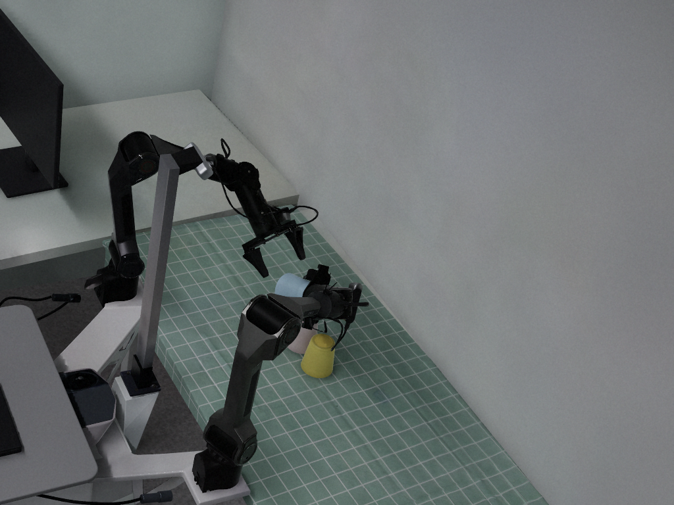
Would you say the yellow cup @ <321, 356> lies more than 100 cm from where the camera is? Answer yes or no. Answer: Yes.
Give me the depth of the spot at <517, 310>. (in centimeters) Answer: 230
How much is the distance from the spot at <608, 66> to the yellow cup @ <321, 356> (centimeters)? Answer: 93
How far off is the spot at <650, 243> from whoever took this picture (centimeters)? Answer: 194
The spot at <458, 416> closer than the spot at <608, 66>? Answer yes or no. Answer: No.
what is distance of the spot at <391, 311> to the camera
(in centimeters) Answer: 274
